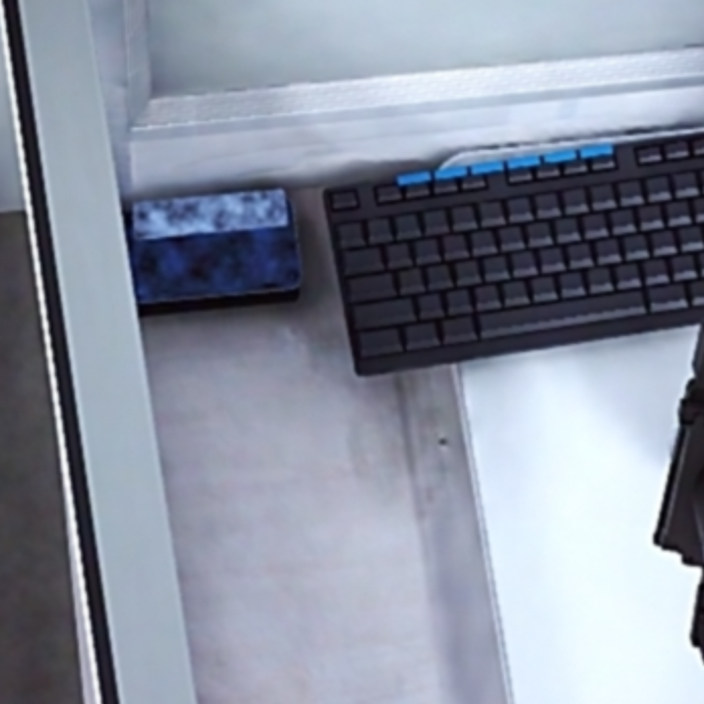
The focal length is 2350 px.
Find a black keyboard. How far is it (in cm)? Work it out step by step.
Pixel: (680, 227)
Edge pixels: (578, 149), (608, 339)
Size in pixels = sqrt((608 - 578)^2 + (339 - 149)^2) = 192 px
Actual size: about 13.1 cm
Depth = focal length * actual size / size in pixels = 2350 * 13.1 / 192 = 160.3 cm
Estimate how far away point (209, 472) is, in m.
1.54
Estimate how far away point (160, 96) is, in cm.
145.8
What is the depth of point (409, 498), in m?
1.54
